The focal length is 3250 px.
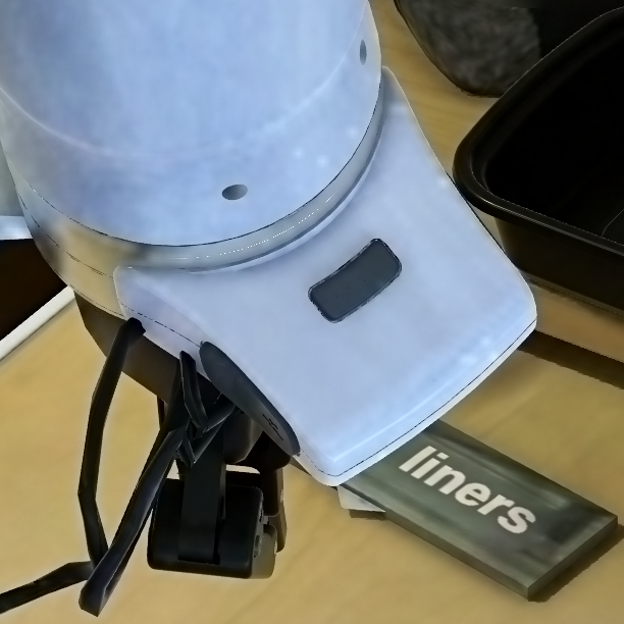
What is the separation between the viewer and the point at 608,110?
120.2cm

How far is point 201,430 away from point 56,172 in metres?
0.07

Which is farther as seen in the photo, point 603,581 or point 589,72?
point 589,72

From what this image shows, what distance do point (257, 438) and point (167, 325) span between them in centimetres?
11.1

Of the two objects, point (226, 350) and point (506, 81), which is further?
point (506, 81)

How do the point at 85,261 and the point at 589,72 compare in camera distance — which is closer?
the point at 85,261

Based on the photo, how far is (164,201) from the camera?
2.287 feet

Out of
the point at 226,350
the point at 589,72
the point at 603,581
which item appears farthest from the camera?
the point at 589,72

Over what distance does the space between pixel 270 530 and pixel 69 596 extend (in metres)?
0.23

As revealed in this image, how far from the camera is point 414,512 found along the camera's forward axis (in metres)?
1.10

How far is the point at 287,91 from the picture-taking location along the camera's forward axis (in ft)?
2.19

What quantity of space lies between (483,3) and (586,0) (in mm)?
40

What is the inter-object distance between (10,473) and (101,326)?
13.76 inches

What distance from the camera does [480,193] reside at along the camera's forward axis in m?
1.11

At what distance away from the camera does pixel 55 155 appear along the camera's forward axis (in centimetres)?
69.9

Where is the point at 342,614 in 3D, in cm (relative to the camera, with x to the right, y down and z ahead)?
(1.0, 10.0, 106.7)

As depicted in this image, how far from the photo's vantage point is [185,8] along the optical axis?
24.63 inches

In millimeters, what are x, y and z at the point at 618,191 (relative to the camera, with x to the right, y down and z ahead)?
(112, -44, 1186)

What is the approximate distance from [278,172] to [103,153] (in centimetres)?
4.1

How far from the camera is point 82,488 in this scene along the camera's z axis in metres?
0.71

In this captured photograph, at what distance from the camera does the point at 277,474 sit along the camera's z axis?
0.87 m

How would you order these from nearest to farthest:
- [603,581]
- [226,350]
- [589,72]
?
[226,350] < [603,581] < [589,72]

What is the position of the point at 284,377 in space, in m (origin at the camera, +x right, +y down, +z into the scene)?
(-0.006, 0.015, 0.717)
